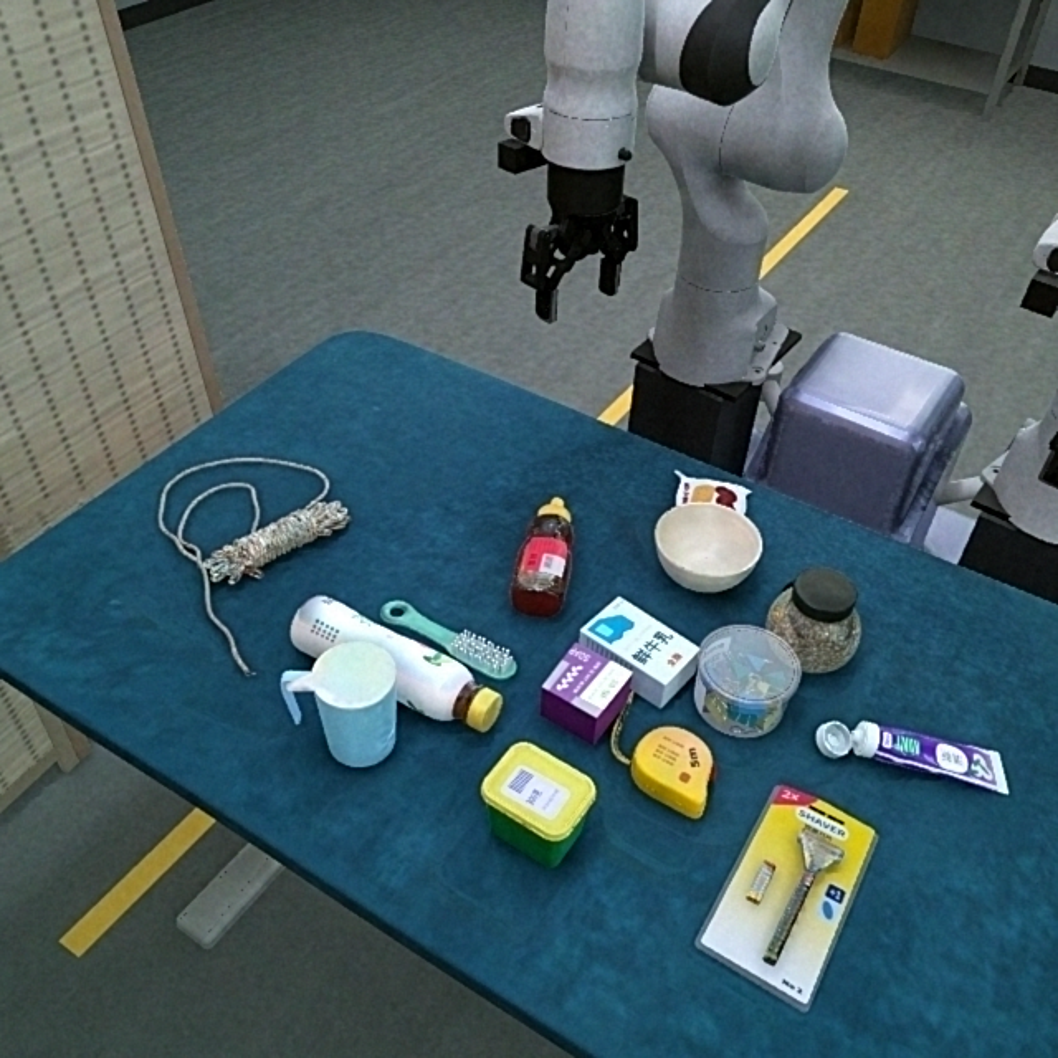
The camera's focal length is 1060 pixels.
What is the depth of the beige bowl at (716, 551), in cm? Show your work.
Physical size ≈ 11.9 cm
Opposite edges: (656, 547), (762, 547)
Size in the image = 762 − 656 = 106 px
Depth = focal length × physical size ÷ size in the image = 1060 × 11.9 ÷ 106 = 119.0 cm
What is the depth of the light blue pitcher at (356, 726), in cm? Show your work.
Physical size ≈ 6.4 cm
Opposite edges: (325, 732), (394, 720)
Size in the image = √((394 − 325)² + (732 − 720)²) = 70 px
Depth = focal length × physical size ÷ size in the image = 1060 × 6.4 ÷ 70 = 96.9 cm
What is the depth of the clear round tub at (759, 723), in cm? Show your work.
Physical size ≈ 8.5 cm
Opposite edges: (694, 698), (778, 723)
Size in the image = √((778 − 694)² + (723 − 698)²) = 88 px
Depth = focal length × physical size ÷ size in the image = 1060 × 8.5 ÷ 88 = 102.4 cm
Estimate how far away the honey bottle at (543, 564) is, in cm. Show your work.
Physical size ≈ 6.1 cm
Opposite edges: (515, 558), (570, 570)
Size in the image = √((570 − 515)² + (570 − 558)²) = 56 px
Depth = focal length × physical size ÷ size in the image = 1060 × 6.1 ÷ 56 = 115.5 cm
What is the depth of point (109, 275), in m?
1.48
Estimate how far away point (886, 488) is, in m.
1.41
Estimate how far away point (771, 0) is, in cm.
94.1
